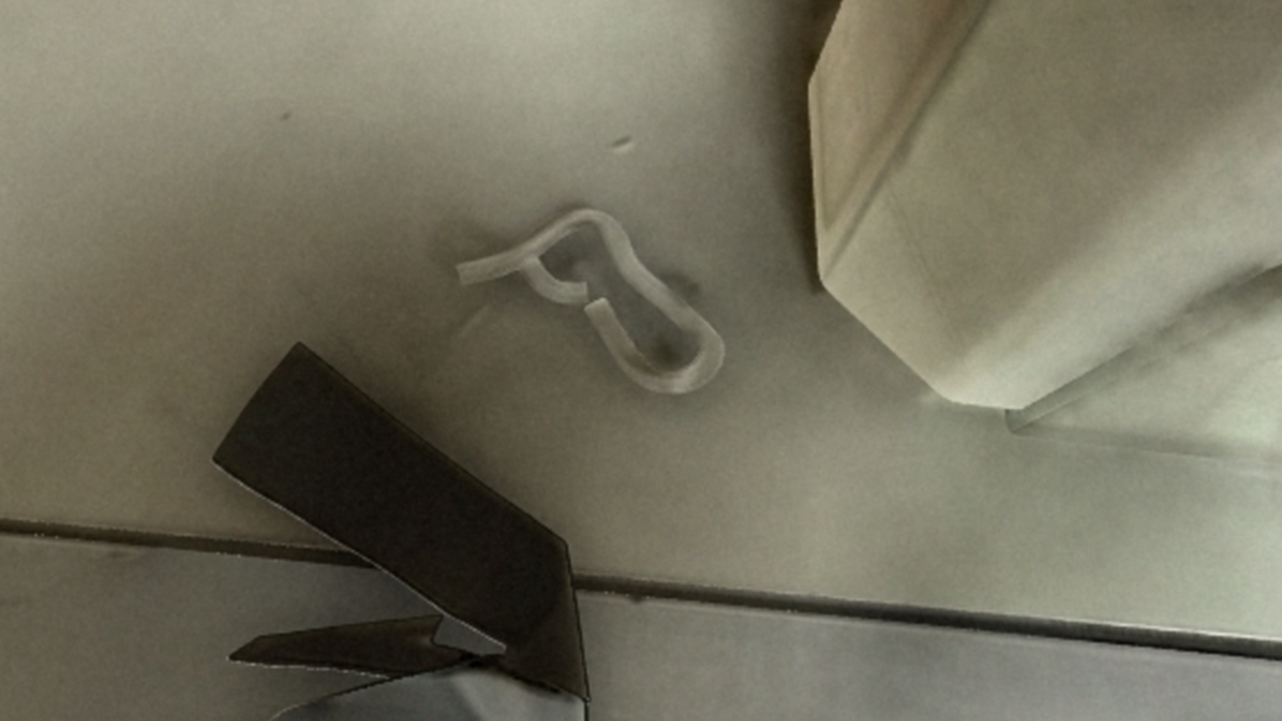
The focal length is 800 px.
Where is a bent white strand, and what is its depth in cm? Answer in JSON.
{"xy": [620, 253], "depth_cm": 16.7}
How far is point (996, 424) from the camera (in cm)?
15.9
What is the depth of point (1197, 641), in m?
0.144
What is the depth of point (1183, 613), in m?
0.146
